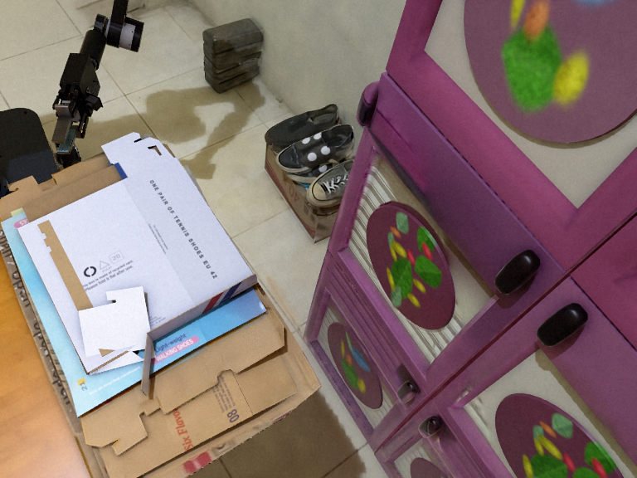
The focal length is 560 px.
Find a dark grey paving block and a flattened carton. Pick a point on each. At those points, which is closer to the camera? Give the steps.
Dark grey paving block: pixel (215, 38), depth ≈ 212.8 cm
Flattened carton: pixel (200, 425), depth ≈ 89.1 cm
Comparison: 89.1 < 212.8
Answer: flattened carton
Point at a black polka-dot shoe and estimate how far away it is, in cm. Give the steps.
Pixel: (307, 156)
Edge pixels: (280, 167), (354, 137)
Size in pixels = √((354 - 280)² + (167 - 137)²) = 80 px
True size ≈ 26.4 cm
Distance from the camera = focal length × true size / size in pixels = 560 × 26.4 / 80 = 184.8 cm
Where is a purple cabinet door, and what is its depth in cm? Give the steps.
Pixel: (384, 376)
Edge pixels: (312, 299), (403, 422)
Size in pixels = √((403 - 312)² + (422 - 299)²) = 153 px
True size ≈ 39.6 cm
Distance from the camera = focal length × true size / size in pixels = 560 × 39.6 / 153 = 144.9 cm
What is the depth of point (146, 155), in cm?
110.0
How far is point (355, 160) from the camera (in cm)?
102.4
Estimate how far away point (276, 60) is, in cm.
221.8
